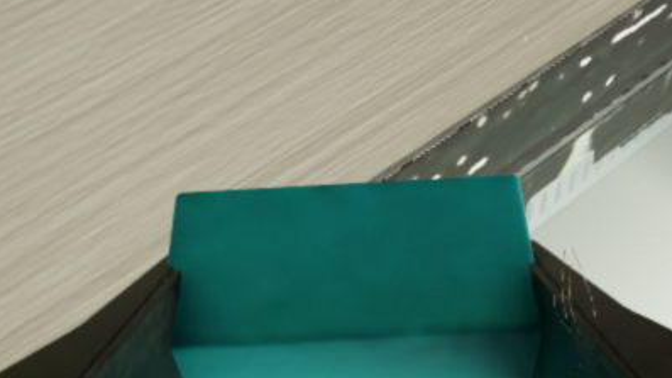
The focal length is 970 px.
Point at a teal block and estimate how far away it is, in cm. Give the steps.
Position in the image: (405, 253)
Edge pixels: (176, 313), (534, 294)
Span in pixels = √((534 − 176)² + (313 − 294)²) = 359 px
Actual span ≈ 4.7 cm
Distance from the camera = focal length × actual span / span in pixels = 970 × 4.7 / 359 = 12.7 cm
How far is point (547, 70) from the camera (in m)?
0.418
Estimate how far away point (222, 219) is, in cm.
13.7
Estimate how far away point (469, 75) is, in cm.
38.0
